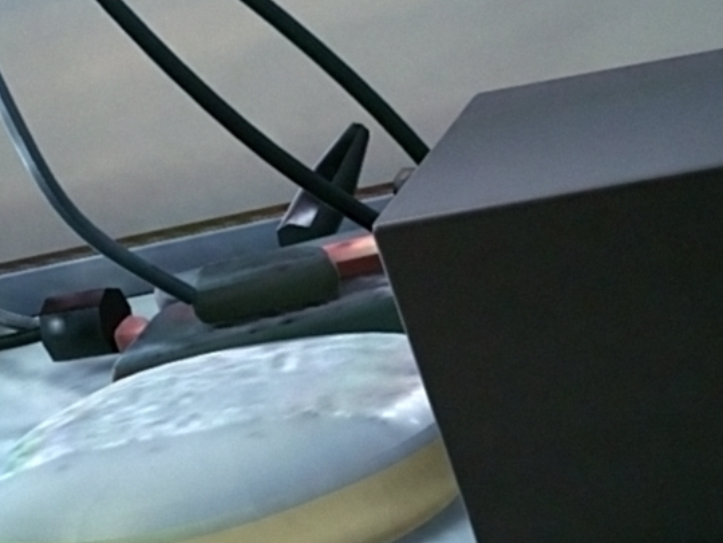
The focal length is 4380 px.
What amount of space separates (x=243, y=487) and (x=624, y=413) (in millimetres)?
93

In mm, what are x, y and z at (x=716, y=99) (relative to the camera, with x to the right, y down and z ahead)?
(66, -32, 810)

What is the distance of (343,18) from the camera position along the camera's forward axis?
1278 mm

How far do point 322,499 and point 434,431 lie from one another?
0.028m

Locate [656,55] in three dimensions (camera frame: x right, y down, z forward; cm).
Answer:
(7.5, -5.5, 111.9)

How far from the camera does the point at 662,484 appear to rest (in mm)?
799

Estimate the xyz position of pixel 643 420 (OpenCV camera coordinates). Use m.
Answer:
(0.051, 0.027, 0.796)

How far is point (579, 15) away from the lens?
1.187 meters

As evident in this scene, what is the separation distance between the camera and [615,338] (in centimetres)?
79.1

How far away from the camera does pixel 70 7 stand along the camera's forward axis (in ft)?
4.676

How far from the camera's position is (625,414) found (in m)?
0.797

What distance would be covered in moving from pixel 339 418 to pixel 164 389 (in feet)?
0.208

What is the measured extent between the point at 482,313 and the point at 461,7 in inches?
17.67

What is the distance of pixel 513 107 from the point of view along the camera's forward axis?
33.58 inches

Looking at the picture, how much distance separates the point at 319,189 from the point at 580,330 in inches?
6.98

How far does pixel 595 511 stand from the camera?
0.807 metres

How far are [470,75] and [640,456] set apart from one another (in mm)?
374

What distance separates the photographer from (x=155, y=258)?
43.78 inches
